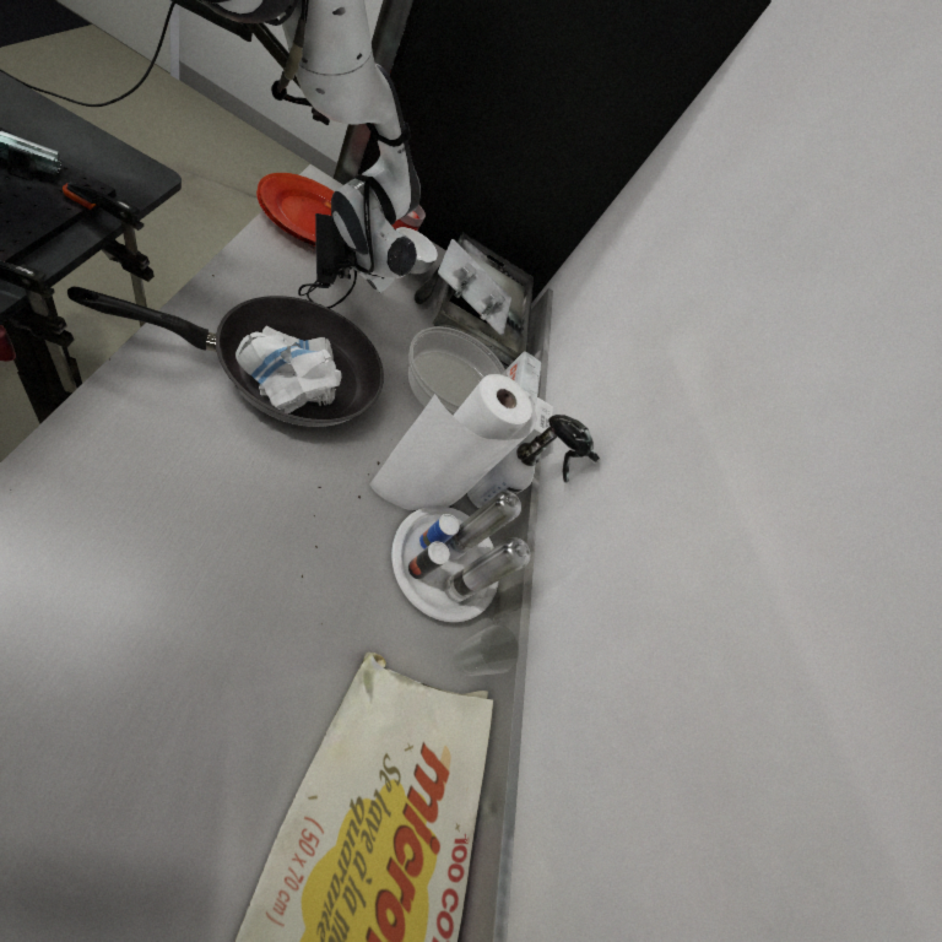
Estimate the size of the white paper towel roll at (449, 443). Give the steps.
Real size ≈ 32.9 cm
Edges: (388, 501), (515, 382)
Size in pixels = √((515 - 388)² + (501 - 382)²) = 174 px
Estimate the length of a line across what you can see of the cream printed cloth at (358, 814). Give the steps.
Real size ≈ 26.4 cm
Edges: (295, 793), (470, 854)
Size in pixels = √((470 - 295)² + (854 - 793)²) = 185 px
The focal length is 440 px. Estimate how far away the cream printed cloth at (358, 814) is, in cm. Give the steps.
Depth = focal length · real size / size in pixels = 440 · 26.4 / 185 = 62.8 cm
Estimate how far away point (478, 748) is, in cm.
69.5
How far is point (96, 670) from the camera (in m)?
0.54
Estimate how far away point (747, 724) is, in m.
0.40
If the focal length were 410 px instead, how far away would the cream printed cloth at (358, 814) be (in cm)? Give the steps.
Depth = focal length · real size / size in pixels = 410 · 26.4 / 185 = 58.5 cm
